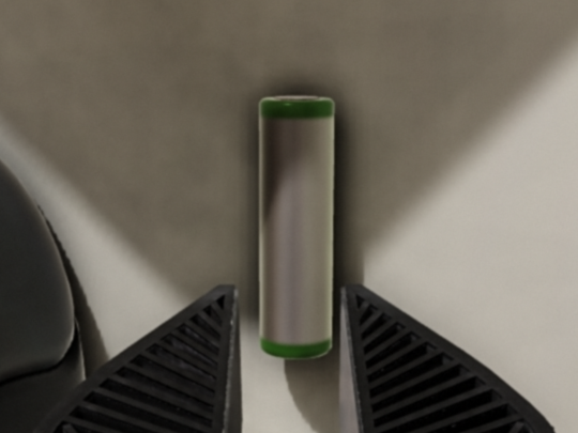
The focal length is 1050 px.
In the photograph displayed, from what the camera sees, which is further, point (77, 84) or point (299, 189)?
point (77, 84)

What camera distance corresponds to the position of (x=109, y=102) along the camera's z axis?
0.694 feet

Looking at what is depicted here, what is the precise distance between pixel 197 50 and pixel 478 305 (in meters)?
0.074

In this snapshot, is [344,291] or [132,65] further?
[132,65]

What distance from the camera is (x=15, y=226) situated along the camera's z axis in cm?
20.0

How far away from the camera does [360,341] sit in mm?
154

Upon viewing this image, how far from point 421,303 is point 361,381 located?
0.208 ft

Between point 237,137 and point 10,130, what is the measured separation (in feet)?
0.160

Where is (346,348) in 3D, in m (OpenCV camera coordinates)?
(0.009, 0.020, 0.158)

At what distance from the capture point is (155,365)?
5.89 inches

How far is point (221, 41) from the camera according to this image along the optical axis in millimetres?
205

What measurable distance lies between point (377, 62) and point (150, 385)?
3.27 inches

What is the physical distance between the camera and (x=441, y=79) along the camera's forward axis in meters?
0.198

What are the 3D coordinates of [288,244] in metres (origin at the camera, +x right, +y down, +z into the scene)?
(0.000, 0.005, 0.194)

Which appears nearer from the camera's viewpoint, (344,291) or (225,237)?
(344,291)

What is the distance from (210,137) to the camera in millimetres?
209

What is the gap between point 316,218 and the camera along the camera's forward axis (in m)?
0.194
